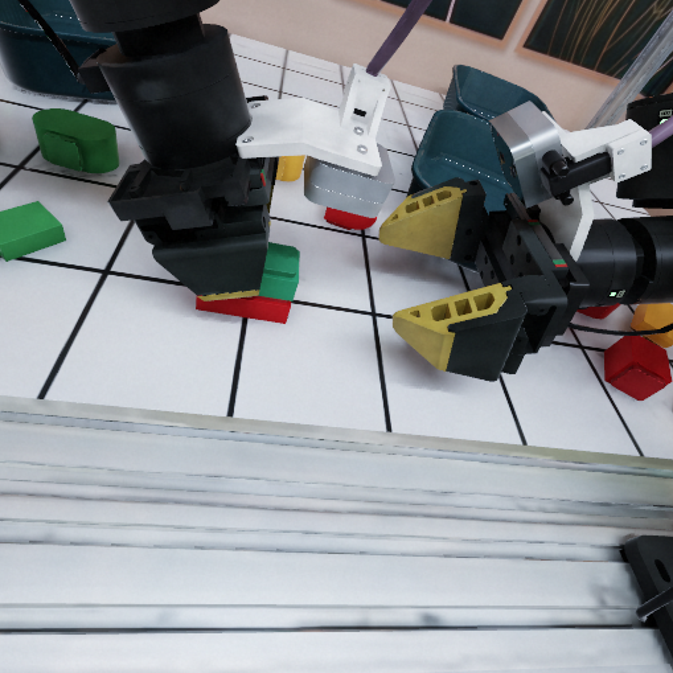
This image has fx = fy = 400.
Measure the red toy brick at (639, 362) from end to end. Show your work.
Real size ≈ 5.1 cm
Edge pixels: (623, 392), (652, 342)
Size in pixels = √((652 − 623)² + (392 − 342)²) = 58 px
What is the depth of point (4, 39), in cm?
36.3
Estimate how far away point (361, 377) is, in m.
0.279
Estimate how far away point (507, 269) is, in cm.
26.8
